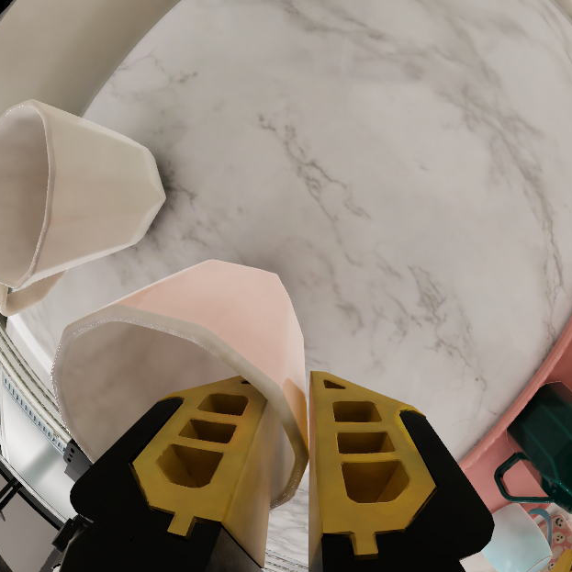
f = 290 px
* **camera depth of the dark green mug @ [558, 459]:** 11.8 cm
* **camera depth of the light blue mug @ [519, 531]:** 17.0 cm
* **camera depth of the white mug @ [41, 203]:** 13.4 cm
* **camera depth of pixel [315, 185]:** 17.3 cm
